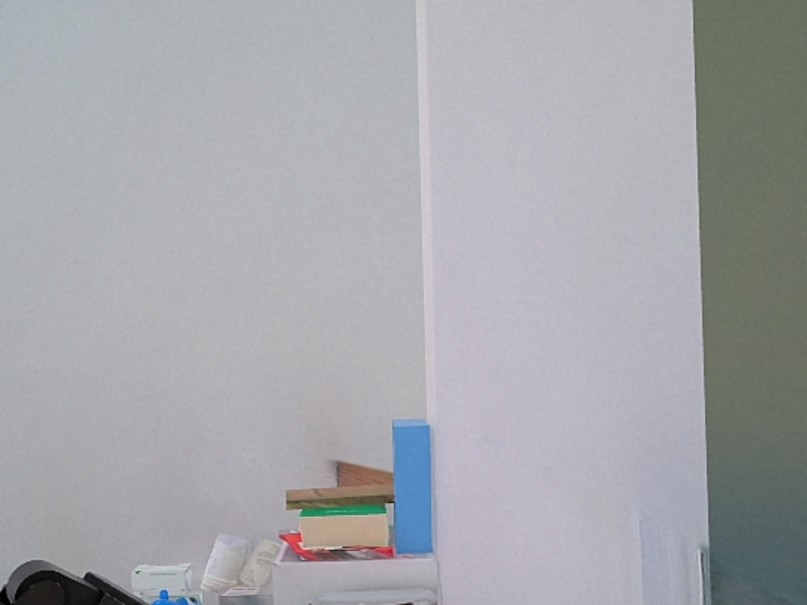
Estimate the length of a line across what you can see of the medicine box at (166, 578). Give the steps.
Real size ~ 9.4 cm
Edge pixels: (132, 580), (191, 578)
Apparent size = sqrt((191 - 132)**2 + (580 - 578)**2) = 59 px
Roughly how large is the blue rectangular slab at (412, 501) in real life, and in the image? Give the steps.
Real size ~ 20.2 cm
Edge pixels: (411, 419), (413, 553)
Apparent size = sqrt((413 - 411)**2 + (553 - 419)**2) = 134 px
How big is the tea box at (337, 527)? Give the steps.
Real size ~ 12.6 cm
Edge pixels: (300, 530), (387, 524)
Apparent size = sqrt((387 - 300)**2 + (530 - 524)**2) = 87 px
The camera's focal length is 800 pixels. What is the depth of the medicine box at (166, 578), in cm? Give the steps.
Depth = focal length * real size / apparent size = 800 * 9.4 / 59 = 127.5 cm
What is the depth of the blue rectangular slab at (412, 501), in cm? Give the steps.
Depth = focal length * real size / apparent size = 800 * 20.2 / 134 = 120.6 cm
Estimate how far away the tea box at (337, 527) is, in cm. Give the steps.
Depth = focal length * real size / apparent size = 800 * 12.6 / 87 = 115.9 cm
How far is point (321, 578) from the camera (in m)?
1.14
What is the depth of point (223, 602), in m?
1.21
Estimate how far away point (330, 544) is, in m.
1.16
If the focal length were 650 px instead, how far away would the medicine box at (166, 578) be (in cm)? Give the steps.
Depth = focal length * real size / apparent size = 650 * 9.4 / 59 = 103.6 cm
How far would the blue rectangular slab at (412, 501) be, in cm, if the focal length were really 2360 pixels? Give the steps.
Depth = focal length * real size / apparent size = 2360 * 20.2 / 134 = 355.8 cm
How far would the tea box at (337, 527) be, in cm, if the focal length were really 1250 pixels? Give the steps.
Depth = focal length * real size / apparent size = 1250 * 12.6 / 87 = 181.0 cm
